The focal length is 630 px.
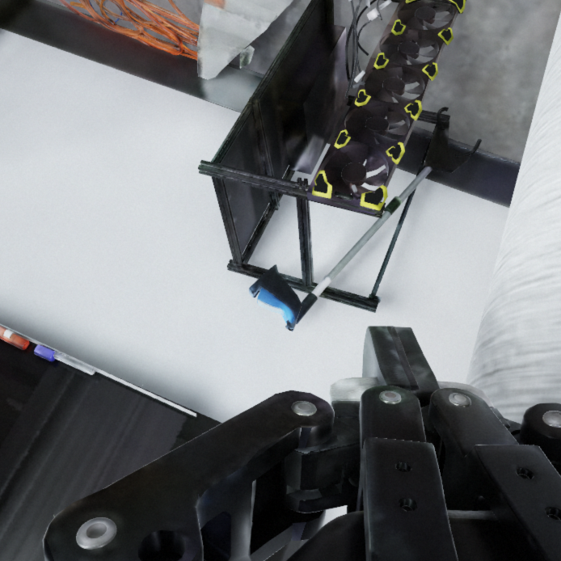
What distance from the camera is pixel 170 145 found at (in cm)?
167.5

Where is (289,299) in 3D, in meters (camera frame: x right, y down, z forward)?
(0.020, 0.042, 1.374)

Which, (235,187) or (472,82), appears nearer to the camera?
(235,187)

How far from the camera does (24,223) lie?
1519mm

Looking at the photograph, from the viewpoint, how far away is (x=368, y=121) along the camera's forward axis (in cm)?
122.3

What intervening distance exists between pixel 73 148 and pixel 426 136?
37.53 inches

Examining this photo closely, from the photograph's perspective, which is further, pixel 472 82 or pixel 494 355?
pixel 472 82

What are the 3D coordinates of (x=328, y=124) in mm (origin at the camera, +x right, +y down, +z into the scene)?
(122, -396, 1598)

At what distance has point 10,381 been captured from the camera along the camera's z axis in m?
1.27

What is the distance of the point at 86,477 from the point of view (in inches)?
46.52

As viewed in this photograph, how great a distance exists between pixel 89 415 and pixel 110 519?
122.6 centimetres

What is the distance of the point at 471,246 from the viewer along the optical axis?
157.0 cm

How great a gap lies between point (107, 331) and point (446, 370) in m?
0.76

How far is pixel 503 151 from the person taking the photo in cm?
169.8

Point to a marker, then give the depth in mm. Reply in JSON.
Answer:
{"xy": [52, 355], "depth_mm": 1276}

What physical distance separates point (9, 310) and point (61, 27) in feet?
3.09

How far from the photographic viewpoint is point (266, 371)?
1.37 m

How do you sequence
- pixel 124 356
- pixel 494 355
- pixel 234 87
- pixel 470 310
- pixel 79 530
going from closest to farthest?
pixel 79 530 < pixel 494 355 < pixel 124 356 < pixel 470 310 < pixel 234 87
